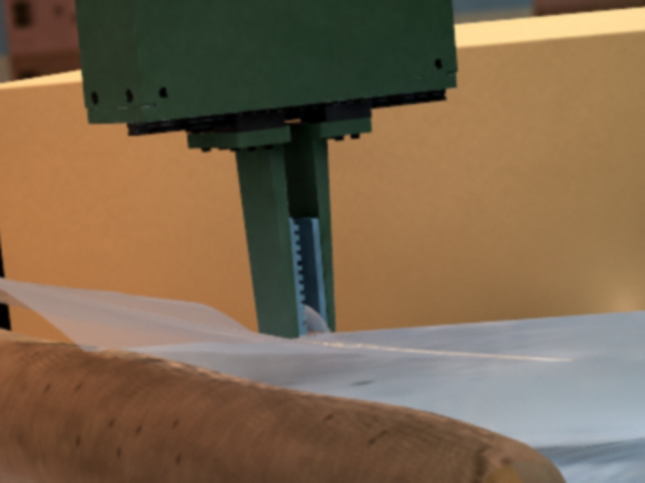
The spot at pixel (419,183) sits 7.1 feet from the camera.
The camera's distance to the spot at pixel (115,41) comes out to 3.5 feet.
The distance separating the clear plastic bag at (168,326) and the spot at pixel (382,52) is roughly 0.9 feet.
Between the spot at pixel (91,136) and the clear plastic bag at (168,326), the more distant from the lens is the spot at pixel (91,136).
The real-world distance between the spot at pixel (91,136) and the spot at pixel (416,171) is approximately 0.9 feet.
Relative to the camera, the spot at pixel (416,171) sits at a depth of 7.1 feet.
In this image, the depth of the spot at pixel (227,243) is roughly 7.3 feet.
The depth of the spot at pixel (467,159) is 7.1 feet.
